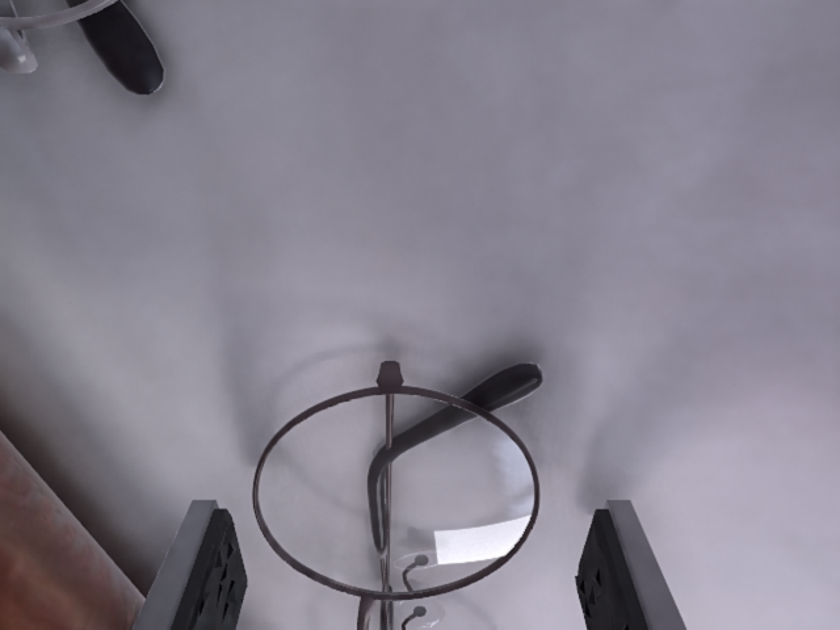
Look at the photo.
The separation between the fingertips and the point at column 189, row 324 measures 56 mm.
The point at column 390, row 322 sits 41 mm from the gripper's fingertips.
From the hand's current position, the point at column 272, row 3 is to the left.
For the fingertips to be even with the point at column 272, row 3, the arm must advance 15 mm.
